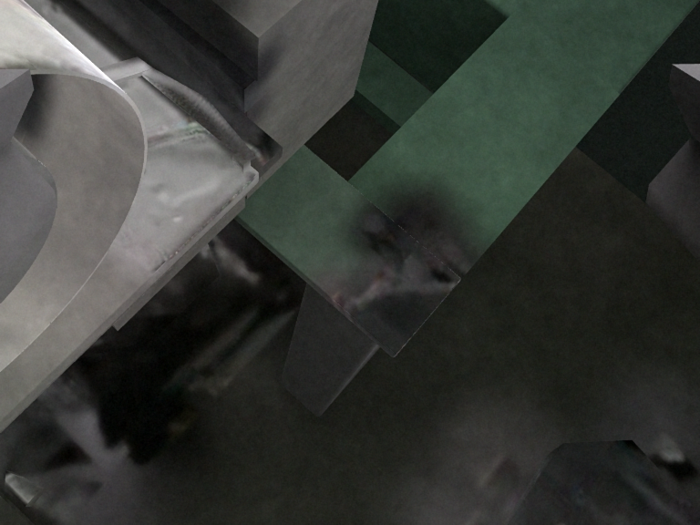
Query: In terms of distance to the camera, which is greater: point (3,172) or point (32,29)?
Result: point (32,29)
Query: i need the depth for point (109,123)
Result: 32.3 centimetres
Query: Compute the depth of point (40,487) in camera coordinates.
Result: 130.8 centimetres
